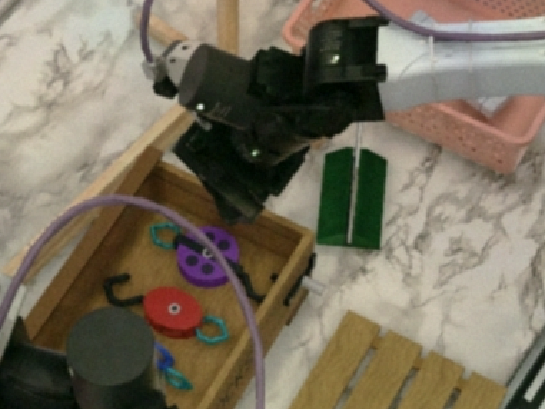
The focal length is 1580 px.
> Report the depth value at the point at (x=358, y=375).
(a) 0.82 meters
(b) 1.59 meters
(b) 1.59 meters
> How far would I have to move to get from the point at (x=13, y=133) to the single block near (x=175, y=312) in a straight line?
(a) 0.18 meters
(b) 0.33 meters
(b) 0.33 meters
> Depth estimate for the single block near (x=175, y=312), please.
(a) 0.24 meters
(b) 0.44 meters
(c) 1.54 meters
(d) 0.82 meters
(c) 1.54 meters
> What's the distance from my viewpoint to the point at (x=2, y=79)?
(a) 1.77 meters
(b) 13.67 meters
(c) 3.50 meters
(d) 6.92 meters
(a) 1.77 meters
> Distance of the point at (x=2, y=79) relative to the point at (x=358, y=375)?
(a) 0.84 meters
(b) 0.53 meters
(b) 0.53 meters
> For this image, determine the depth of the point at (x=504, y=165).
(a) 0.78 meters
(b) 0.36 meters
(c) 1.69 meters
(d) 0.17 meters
(c) 1.69 meters
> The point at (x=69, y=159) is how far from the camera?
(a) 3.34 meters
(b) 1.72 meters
(b) 1.72 meters
